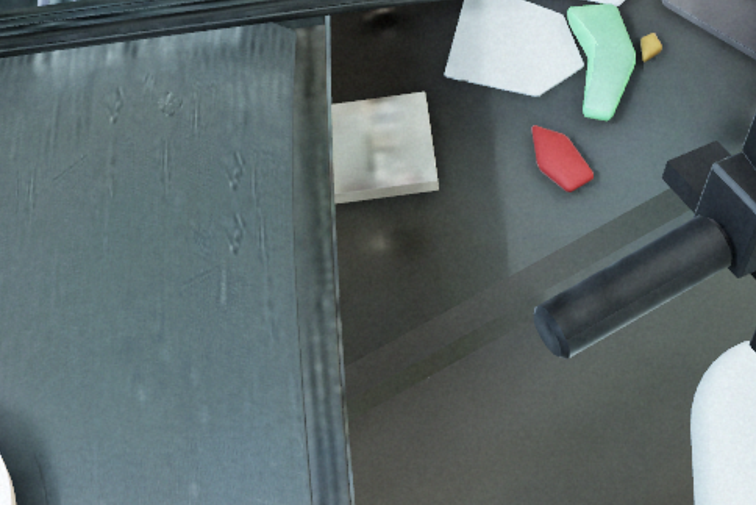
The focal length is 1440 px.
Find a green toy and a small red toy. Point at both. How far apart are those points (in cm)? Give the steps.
Green toy: at (606, 21), depth ≈ 97.1 cm
Small red toy: at (550, 158), depth ≈ 92.5 cm
Difference in the image plane ≈ 10.4 cm
Depth difference = 97.1 − 92.5 = 4.6 cm
Straight-line distance = √(difference in the image plane² + depth difference²) = √(10.4² + 4.6²) = 11.4 cm
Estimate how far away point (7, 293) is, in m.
0.748
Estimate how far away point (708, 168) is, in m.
0.616
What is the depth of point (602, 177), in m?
0.926
